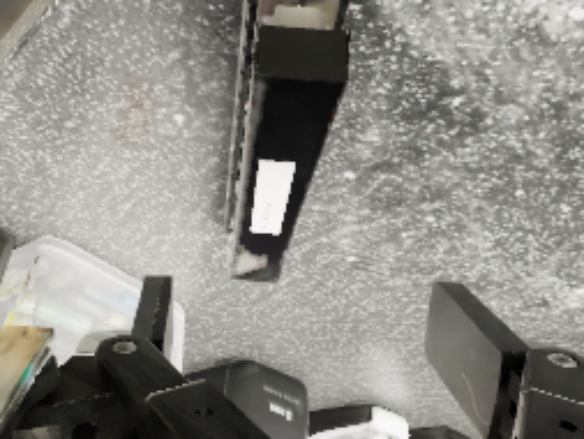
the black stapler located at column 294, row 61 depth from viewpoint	6.7 inches
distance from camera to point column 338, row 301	16.1 inches
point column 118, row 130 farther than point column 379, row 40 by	1.6 inches
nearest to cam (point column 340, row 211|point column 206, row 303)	Point column 340, row 211
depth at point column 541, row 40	9.2 inches
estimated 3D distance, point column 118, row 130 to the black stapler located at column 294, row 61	5.2 inches
